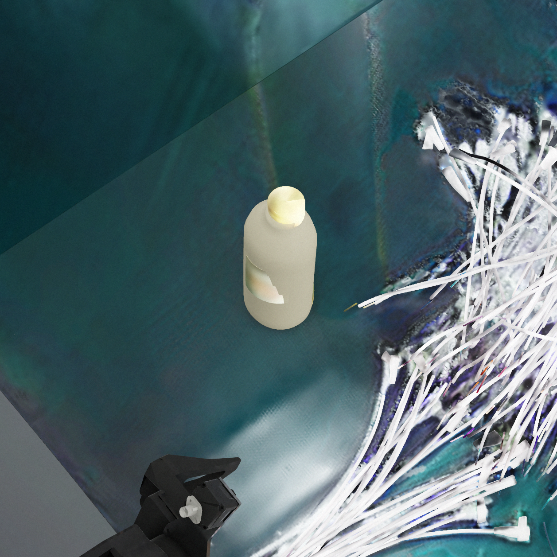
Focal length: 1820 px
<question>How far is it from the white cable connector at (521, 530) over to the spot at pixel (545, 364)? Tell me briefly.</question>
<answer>approx 14 cm</answer>
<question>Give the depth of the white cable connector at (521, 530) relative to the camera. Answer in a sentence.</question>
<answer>I'd say 149 cm.</answer>
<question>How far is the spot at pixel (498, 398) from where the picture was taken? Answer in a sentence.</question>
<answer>I'd estimate 152 cm.</answer>
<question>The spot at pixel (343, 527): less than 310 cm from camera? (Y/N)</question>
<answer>Y.</answer>
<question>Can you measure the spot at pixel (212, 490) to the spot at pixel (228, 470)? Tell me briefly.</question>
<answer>About 15 cm, straight-line.</answer>
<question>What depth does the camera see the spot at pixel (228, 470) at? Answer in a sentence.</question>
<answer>Its depth is about 141 cm.</answer>
